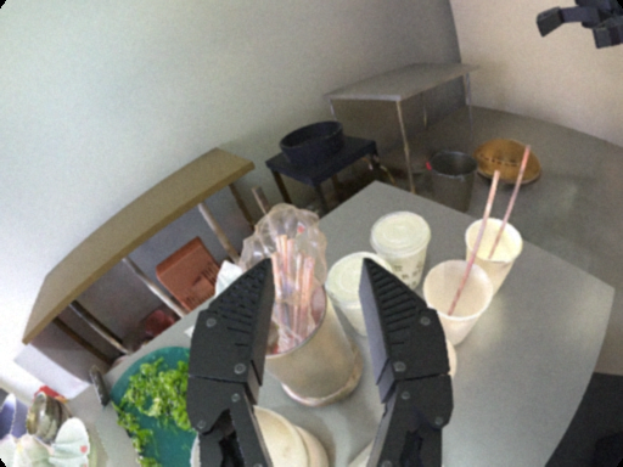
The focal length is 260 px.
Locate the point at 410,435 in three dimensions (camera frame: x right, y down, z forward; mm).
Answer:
(36, 73, 71)

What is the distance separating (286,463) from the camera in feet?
0.534

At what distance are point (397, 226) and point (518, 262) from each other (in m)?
0.230

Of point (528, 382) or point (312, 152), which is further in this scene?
point (312, 152)

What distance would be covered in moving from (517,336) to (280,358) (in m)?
0.309

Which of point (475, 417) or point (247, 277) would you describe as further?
point (475, 417)

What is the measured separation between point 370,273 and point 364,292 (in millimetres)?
14

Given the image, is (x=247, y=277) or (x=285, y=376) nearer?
(x=247, y=277)

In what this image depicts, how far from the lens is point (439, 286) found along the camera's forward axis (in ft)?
0.978

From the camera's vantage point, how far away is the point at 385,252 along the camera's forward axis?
12.65 inches

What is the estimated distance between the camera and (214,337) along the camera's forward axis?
0.100 metres

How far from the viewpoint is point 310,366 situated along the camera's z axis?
22.1 centimetres

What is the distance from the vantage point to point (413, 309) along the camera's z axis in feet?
0.375

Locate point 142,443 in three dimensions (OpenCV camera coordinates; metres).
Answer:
(-0.269, 0.335, 0.266)

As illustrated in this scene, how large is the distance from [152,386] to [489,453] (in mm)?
495

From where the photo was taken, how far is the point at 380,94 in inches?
53.33

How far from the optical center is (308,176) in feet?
3.997
